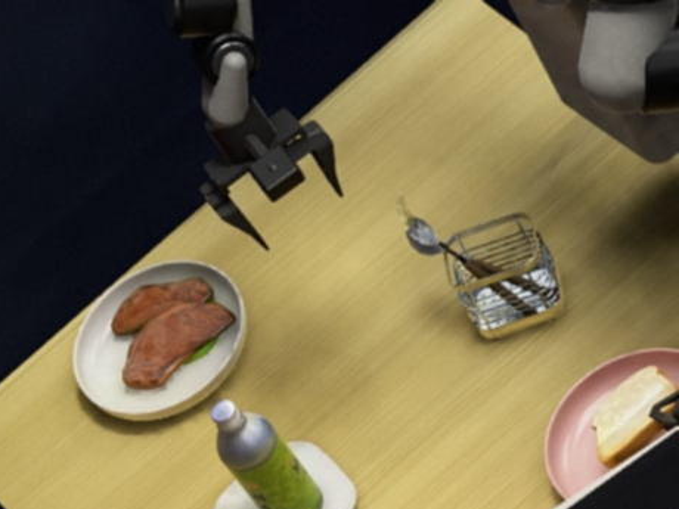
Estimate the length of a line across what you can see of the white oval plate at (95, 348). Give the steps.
True span ≈ 20.1 cm
Edges: (96, 405), (225, 276)
Apparent span = sqrt((225 - 96)^2 + (405 - 276)^2) = 182 px
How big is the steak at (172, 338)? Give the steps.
True span ≈ 13.2 cm
Edges: (124, 381), (213, 302)
Apparent span = sqrt((213 - 124)^2 + (381 - 302)^2) = 119 px
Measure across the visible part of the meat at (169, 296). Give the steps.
True span ≈ 11.4 cm
Edges: (112, 321), (205, 281)
Apparent span = sqrt((205 - 112)^2 + (321 - 281)^2) = 101 px
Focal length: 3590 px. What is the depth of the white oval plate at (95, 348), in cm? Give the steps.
Depth = focal length * true span / apparent span = 3590 * 20.1 / 182 = 396.5 cm
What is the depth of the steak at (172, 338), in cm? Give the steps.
Depth = focal length * true span / apparent span = 3590 * 13.2 / 119 = 398.2 cm
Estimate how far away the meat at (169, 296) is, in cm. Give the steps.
Depth = focal length * true span / apparent span = 3590 * 11.4 / 101 = 405.2 cm
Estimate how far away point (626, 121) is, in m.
3.53
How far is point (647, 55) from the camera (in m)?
3.27
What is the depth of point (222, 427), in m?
3.61
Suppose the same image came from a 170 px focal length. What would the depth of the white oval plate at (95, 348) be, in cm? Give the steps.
Depth = focal length * true span / apparent span = 170 * 20.1 / 182 = 18.8 cm
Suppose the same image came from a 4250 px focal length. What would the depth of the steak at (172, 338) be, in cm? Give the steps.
Depth = focal length * true span / apparent span = 4250 * 13.2 / 119 = 471.4 cm
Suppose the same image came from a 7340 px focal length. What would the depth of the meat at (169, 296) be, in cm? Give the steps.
Depth = focal length * true span / apparent span = 7340 * 11.4 / 101 = 828.5 cm
